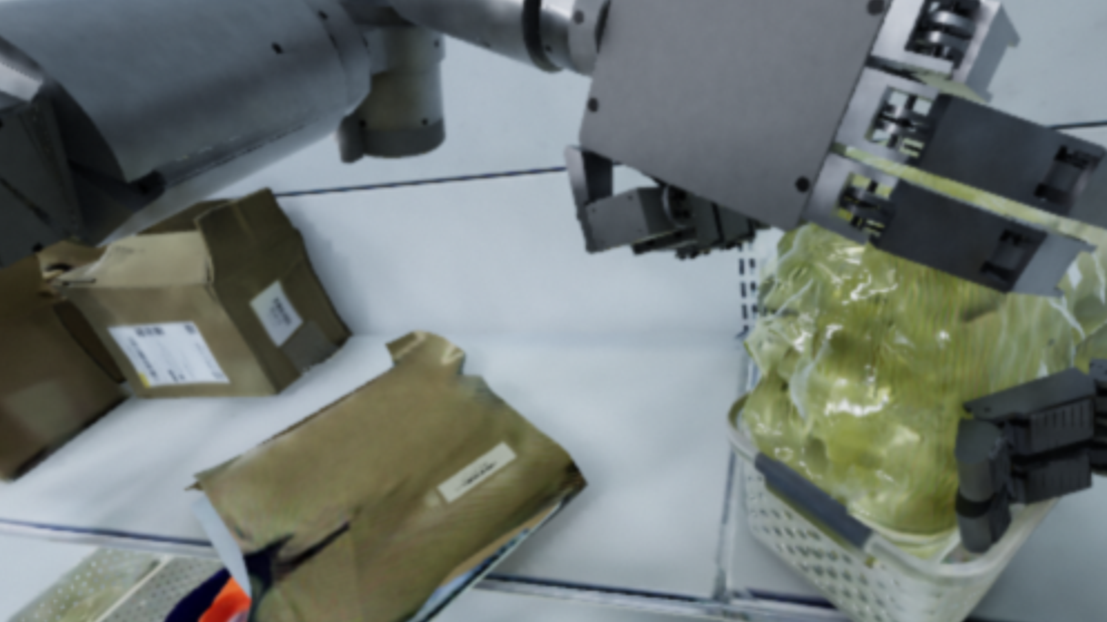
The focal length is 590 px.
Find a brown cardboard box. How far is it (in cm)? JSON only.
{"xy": [243, 297], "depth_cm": 57.7}
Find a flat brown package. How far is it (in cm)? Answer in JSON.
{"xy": [437, 467], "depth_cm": 45.7}
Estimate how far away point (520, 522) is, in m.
0.404
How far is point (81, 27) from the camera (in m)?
0.174
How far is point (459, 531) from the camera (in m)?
0.403
